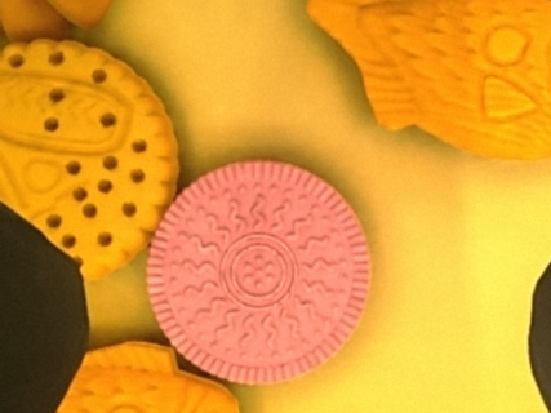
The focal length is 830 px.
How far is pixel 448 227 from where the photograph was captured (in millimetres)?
173

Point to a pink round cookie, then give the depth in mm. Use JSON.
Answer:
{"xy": [269, 285], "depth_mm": 168}

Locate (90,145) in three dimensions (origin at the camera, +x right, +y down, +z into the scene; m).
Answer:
(-0.036, -0.012, 0.167)

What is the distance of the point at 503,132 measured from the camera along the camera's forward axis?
6.21 inches

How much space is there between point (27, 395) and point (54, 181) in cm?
8.1

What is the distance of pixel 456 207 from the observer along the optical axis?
173 mm

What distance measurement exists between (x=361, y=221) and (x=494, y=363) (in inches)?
1.62

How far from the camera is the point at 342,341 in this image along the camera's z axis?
166 millimetres

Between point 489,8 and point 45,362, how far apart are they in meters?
0.11

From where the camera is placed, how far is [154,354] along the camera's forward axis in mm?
169

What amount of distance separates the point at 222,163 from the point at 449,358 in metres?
0.06

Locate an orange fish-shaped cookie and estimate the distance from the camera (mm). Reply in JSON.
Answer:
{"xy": [484, 84], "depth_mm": 157}

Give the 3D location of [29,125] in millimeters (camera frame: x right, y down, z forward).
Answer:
(-48, -16, 167)

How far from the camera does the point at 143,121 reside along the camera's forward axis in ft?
0.54

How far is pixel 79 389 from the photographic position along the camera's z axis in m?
0.17

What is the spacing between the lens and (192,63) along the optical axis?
0.580 ft
